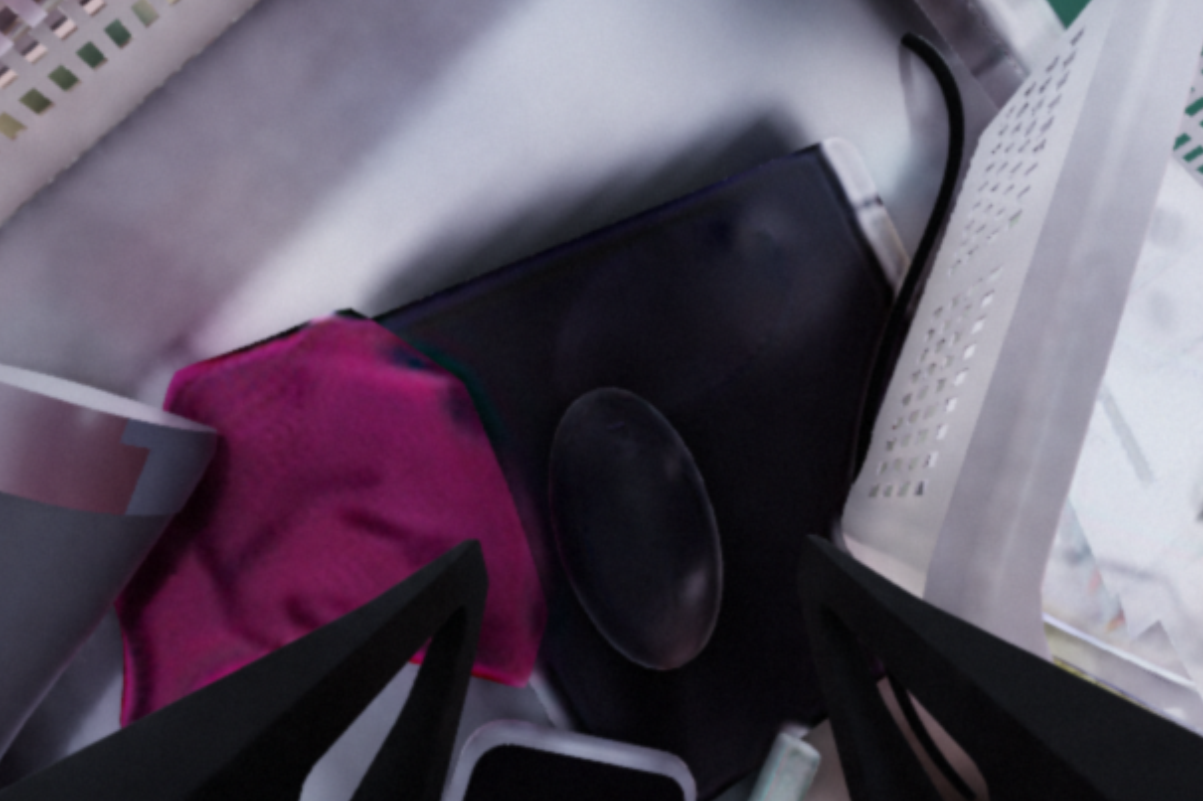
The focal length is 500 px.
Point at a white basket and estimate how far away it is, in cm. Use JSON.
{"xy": [26, 142], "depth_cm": 15.0}
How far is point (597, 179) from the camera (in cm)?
20.5
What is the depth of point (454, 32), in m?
0.20
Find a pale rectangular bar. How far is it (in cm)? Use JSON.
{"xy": [788, 752], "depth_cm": 20.1}
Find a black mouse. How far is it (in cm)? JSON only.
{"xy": [671, 581], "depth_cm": 16.7}
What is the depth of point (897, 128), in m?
0.24
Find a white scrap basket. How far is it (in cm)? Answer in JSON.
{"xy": [1094, 124], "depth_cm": 12.6}
